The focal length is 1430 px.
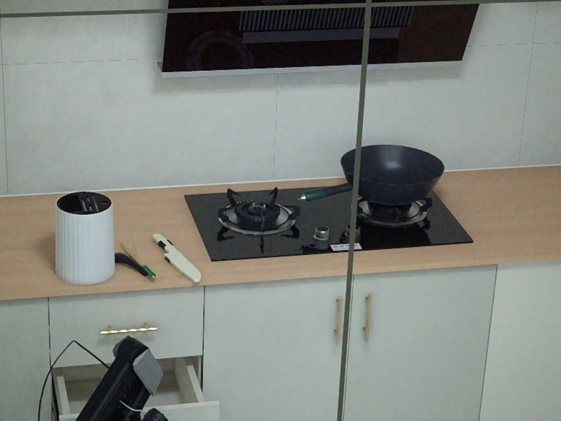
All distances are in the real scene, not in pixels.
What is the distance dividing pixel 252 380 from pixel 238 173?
0.683 metres

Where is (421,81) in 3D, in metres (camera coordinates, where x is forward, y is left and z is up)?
(4.297, -0.424, 0.387)

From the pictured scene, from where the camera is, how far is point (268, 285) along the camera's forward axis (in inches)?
149.78

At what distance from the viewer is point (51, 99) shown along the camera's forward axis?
405.4cm

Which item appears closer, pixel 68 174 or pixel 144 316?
pixel 144 316

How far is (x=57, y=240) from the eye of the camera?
3.671 meters

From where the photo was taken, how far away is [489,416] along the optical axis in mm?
4163

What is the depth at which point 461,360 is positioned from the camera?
4.056 m

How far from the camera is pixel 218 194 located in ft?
13.796

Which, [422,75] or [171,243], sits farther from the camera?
[422,75]

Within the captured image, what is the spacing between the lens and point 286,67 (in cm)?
408.1

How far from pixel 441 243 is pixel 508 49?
2.352 feet

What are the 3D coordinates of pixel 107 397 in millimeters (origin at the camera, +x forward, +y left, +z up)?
(3296, 400, -430)

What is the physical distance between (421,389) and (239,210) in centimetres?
72.5

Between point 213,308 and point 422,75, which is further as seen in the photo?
point 422,75

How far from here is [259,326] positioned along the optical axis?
3.852 m

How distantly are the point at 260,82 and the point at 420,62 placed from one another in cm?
47.0
